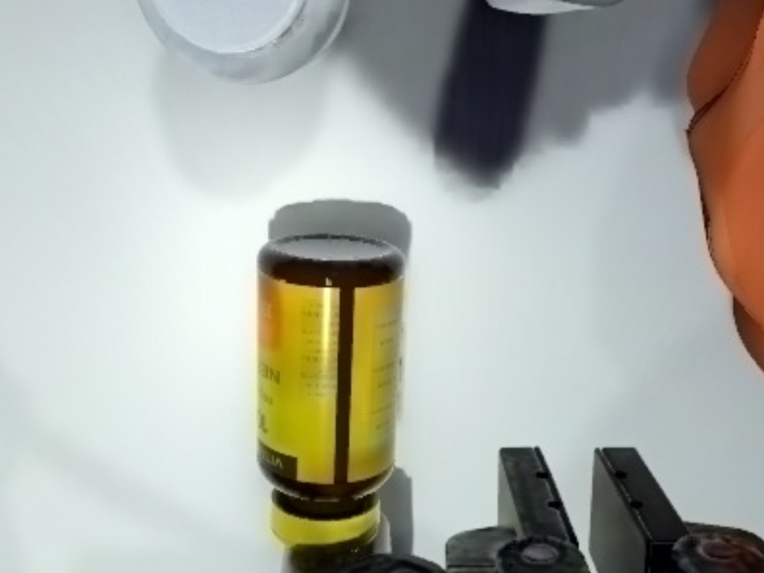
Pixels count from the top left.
Q1. how far in front of the tool tip is the yellow bottle at (301, 323), along the approach
A1. 141 mm from the fingertips.

Q2. If the hand keeps moving straight where it points, how far until the fingertips are level with point (91, 305)?
A2. 189 mm along the approach axis.

Q3. So how far away from us is point (359, 411) in this picture?
A3. The camera is 317 mm from point (359, 411).

Q4. For the next grasp on the yellow bottle at (301, 323), shift left or shift right?
A4. I'd say left.

